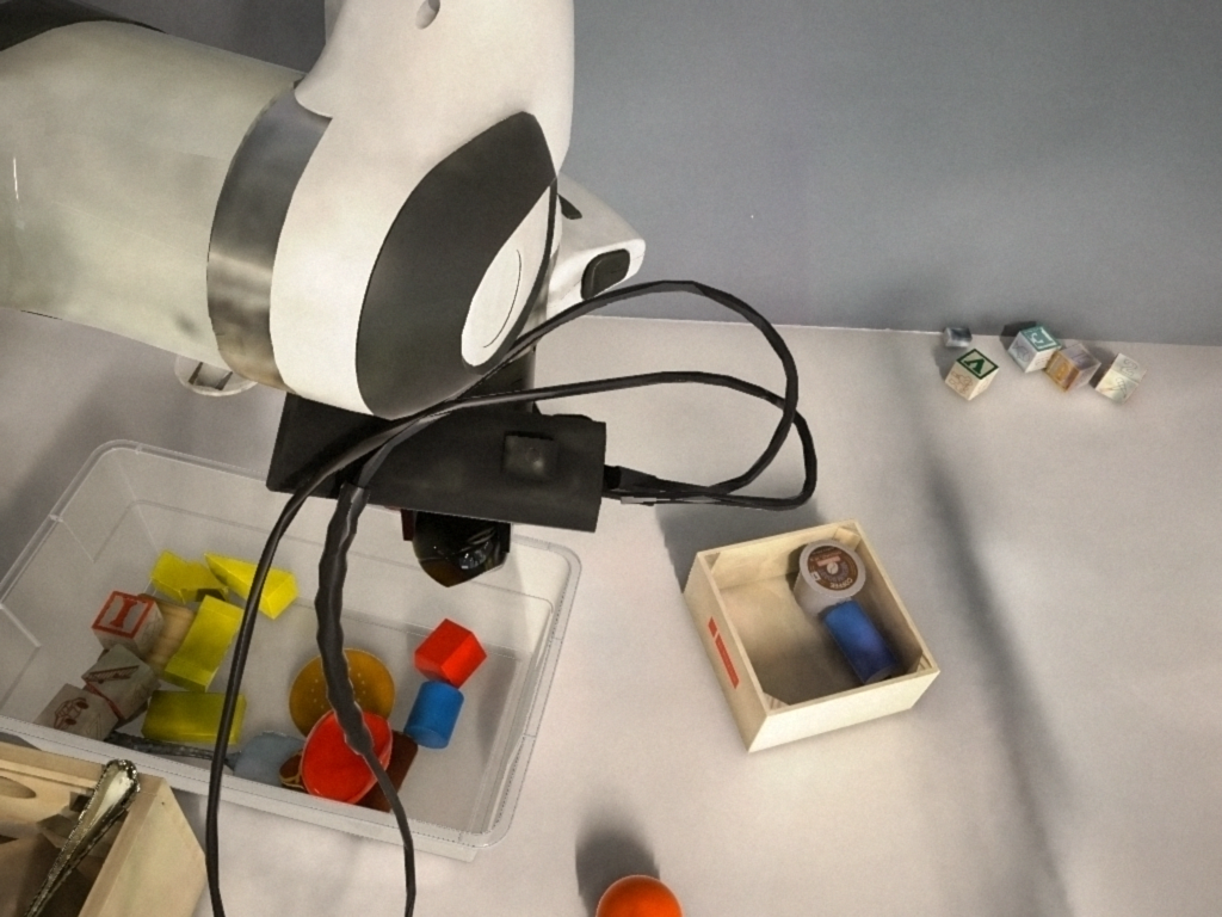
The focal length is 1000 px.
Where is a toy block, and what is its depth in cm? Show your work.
Location: (136, 616)
Edge pixels: (101, 609), (155, 639)
Size in pixels = √((155 - 101)² + (639 - 609)²) = 62 px
True size ≈ 4.0 cm
Depth = focal length · true size / size in pixels = 1000 · 4.0 / 62 = 64.5 cm
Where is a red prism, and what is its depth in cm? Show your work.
Location: (451, 648)
Edge pixels: (428, 636), (471, 674)
Size in pixels = √((471 - 428)² + (674 - 636)²) = 57 px
True size ≈ 3.9 cm
Depth = focal length · true size / size in pixels = 1000 · 3.9 / 57 = 68.4 cm
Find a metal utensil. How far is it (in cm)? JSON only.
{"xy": [118, 793], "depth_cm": 49.6}
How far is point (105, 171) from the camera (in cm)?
27.4
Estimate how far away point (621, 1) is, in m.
0.712
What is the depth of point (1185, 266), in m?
0.941
